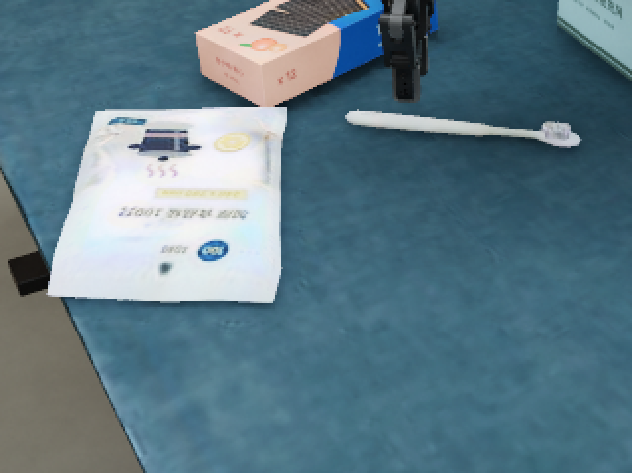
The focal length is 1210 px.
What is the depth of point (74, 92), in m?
1.149
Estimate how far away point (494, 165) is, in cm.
98.1
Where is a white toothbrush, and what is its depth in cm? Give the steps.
Position in the image: (567, 139)
Edge pixels: (349, 112), (580, 136)
Apparent size = √((580 − 349)² + (136 − 112)²) = 232 px
True size ≈ 19.1 cm
Distance from the camera = focal length × true size / apparent size = 1210 × 19.1 / 232 = 99.6 cm
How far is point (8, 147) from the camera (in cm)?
107.6
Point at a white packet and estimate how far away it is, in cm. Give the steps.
Position in the image: (209, 202)
Edge pixels: (73, 201), (281, 205)
Apparent size = √((281 − 73)² + (205 − 201)²) = 208 px
True size ≈ 16.9 cm
Distance from the camera = focal length × true size / apparent size = 1210 × 16.9 / 208 = 98.3 cm
